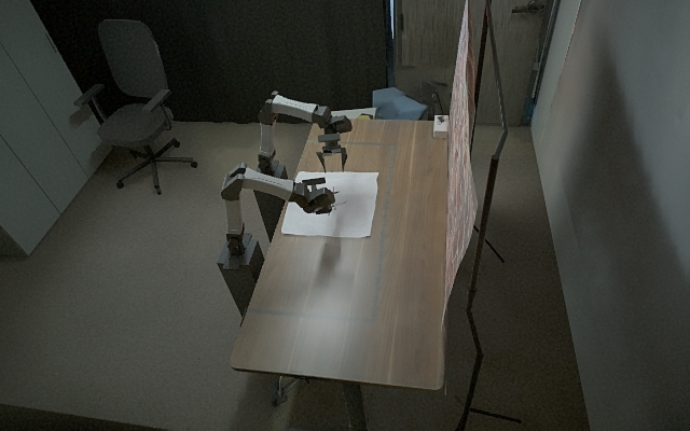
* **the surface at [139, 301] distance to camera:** 2.94 metres
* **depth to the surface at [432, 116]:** 3.50 metres
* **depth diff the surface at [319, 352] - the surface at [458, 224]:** 0.29 metres
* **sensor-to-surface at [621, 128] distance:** 1.99 metres
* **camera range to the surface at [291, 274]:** 1.88 metres
